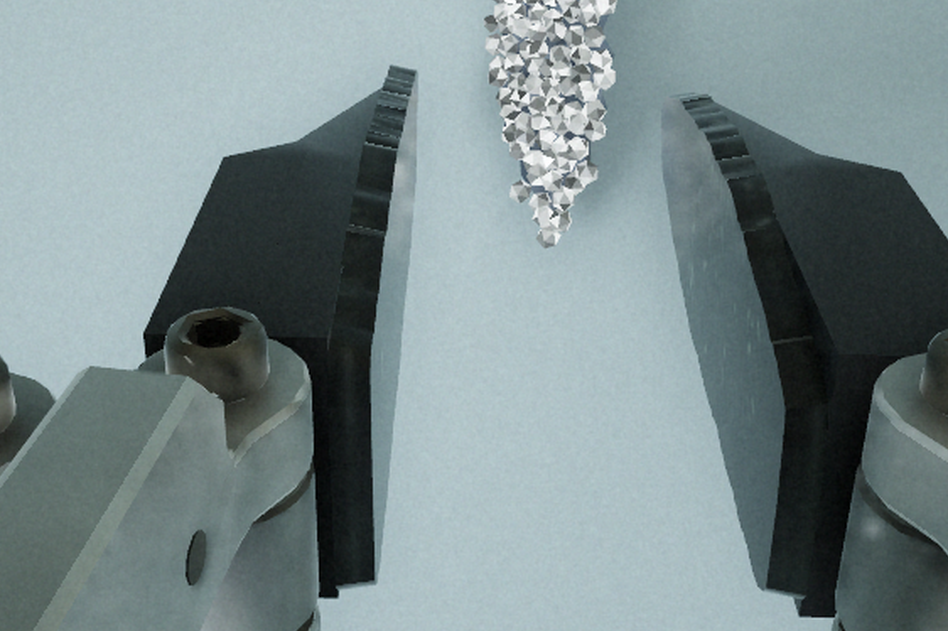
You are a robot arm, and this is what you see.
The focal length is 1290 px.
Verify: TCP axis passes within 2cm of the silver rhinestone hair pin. yes
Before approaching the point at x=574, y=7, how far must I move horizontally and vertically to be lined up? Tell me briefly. Approximately 0.4cm to the right and 0.9cm up.
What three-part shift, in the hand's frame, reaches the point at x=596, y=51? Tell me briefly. Approximately 0.6cm to the right, 0.5cm up and 0.6cm forward.
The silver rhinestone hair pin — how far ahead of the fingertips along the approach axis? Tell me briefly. Close to 1.0cm.
